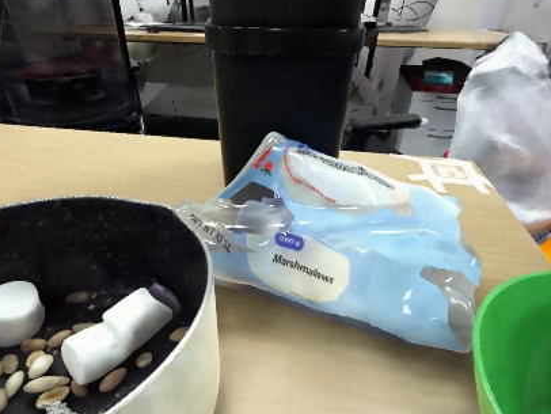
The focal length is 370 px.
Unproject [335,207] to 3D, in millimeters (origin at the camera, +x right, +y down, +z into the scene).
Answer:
(41, 0, 252)

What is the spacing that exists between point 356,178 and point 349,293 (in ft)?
0.270

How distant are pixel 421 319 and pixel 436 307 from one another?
11mm

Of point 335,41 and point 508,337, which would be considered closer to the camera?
point 508,337

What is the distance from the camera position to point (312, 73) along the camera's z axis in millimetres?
283

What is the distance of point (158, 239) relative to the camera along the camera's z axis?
0.225m

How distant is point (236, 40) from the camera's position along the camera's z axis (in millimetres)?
267

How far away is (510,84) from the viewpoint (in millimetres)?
629

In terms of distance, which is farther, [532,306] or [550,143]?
[550,143]

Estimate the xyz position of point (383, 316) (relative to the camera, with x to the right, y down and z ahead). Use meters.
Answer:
(0.066, 0.067, 0.223)

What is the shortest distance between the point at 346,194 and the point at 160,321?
0.476 feet

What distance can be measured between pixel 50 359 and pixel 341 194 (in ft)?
0.666

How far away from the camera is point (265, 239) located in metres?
0.226

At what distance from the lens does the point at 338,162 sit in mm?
273

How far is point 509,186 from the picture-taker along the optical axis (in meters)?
0.625

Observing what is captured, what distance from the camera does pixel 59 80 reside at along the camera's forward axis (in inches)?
55.96

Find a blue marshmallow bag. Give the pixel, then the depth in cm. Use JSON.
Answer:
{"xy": [293, 226], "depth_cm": 22.8}

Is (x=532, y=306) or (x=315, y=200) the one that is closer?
(x=532, y=306)
